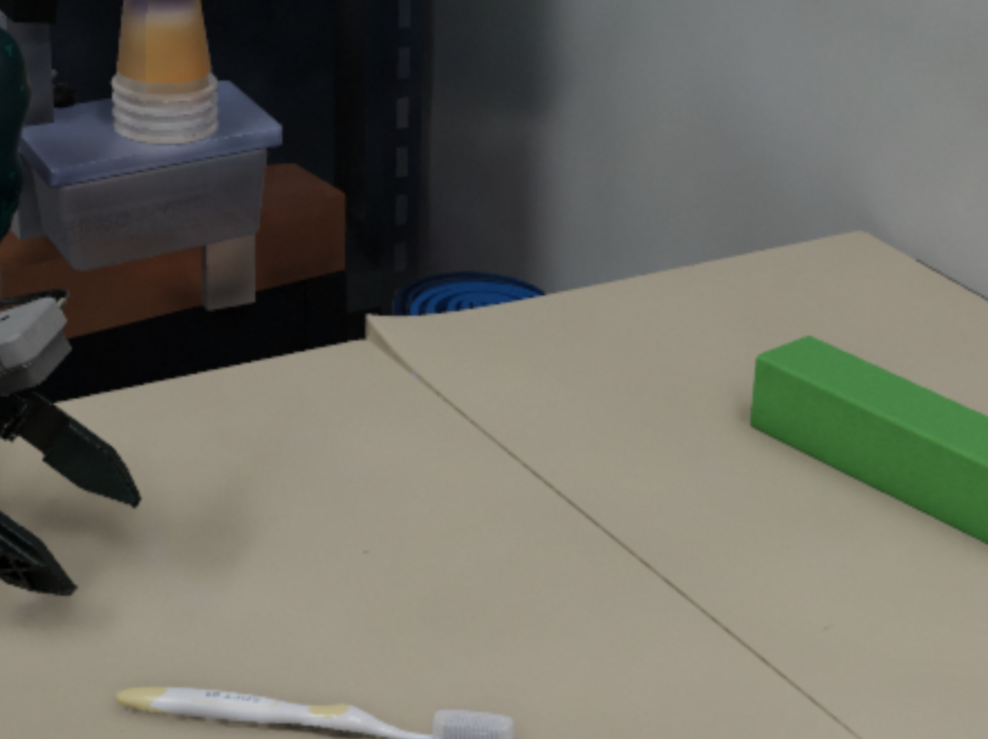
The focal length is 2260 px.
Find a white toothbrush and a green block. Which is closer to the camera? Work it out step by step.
White toothbrush: at (213, 704), depth ≈ 105.3 cm
Green block: at (827, 399), depth ≈ 132.0 cm
Comparison: 105.3 < 132.0
Closer: white toothbrush
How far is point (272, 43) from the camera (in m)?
2.209
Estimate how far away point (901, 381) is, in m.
1.333
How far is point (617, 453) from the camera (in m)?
1.329
